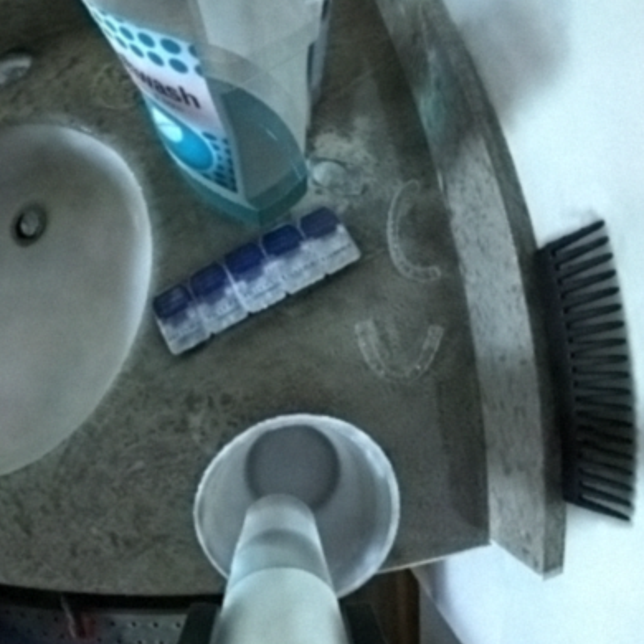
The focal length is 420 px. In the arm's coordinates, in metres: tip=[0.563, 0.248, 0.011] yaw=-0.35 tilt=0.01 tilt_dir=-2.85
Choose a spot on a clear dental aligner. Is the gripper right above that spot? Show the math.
Clear dental aligner: pixel (405, 269)
Where the gripper would land: (281, 613)
Gap right in the picture ~ 0.087 m
Gap up in the picture ~ 0.144 m
Picture right, in the arm's axes = (cos(yaw), sin(yaw)) = (cos(-0.35), sin(-0.35)) = (0.939, -0.343)
Picture up, in the arm's axes = (-sin(yaw), cos(yaw)) = (0.343, 0.939)
Move = gap right * picture right + gap up * picture up = 0.087 * (0.939, -0.343) + 0.144 * (0.343, 0.939) = (0.131, 0.105) m
Target = tip + move = (0.563, 0.248) + (0.131, 0.105) = (0.694, 0.353) m
Length of the move = sqrt(0.131**2 + 0.105**2) = 0.168 m
Lined up (within 0.02 m)? 0.168 >= 0.02, so no
